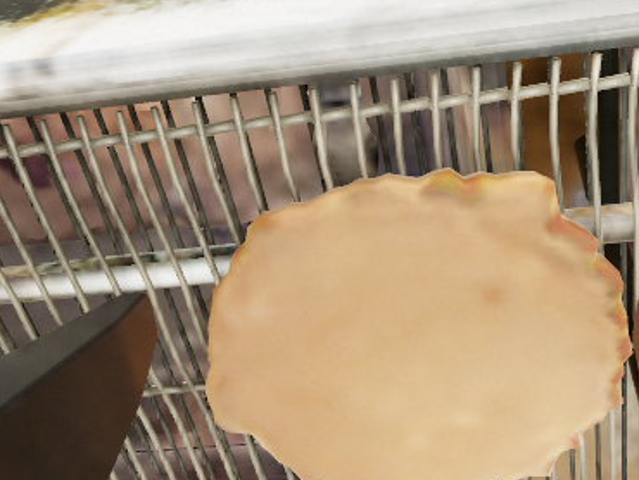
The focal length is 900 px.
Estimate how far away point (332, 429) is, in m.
0.21
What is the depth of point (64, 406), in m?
0.13
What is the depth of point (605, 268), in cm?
18.1
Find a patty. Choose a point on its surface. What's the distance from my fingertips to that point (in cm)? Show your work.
Where the fingertips would meet: at (394, 308), depth ≈ 15.9 cm
Patty: at (349, 306), depth ≈ 18.5 cm
Ahead = object depth - fingertip depth = 18.5 - 15.9 = 2.6 cm
Right of the fingertips ≈ -1.0 cm
Down from the fingertips ≈ 0.1 cm
Total distance = sqrt(ahead^2 + right^2 + down^2) = sqrt(2.6^2 + (-1.0)^2 + 0.1^2) = 2.8 cm
